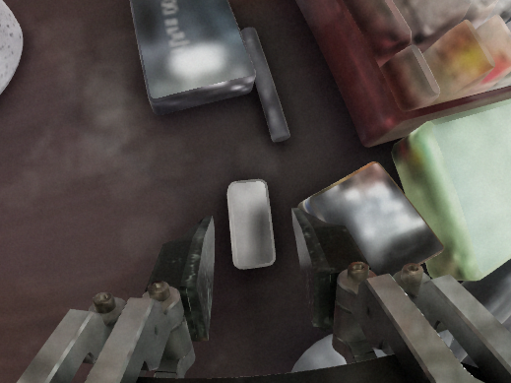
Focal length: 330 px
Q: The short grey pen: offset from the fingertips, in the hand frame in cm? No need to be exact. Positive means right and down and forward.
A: [1, -4, 5]
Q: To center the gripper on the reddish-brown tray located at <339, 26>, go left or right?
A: right
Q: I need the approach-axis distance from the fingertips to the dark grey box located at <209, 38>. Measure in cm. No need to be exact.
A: 5
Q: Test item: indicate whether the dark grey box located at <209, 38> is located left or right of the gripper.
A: left
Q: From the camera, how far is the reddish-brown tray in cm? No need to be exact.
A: 17
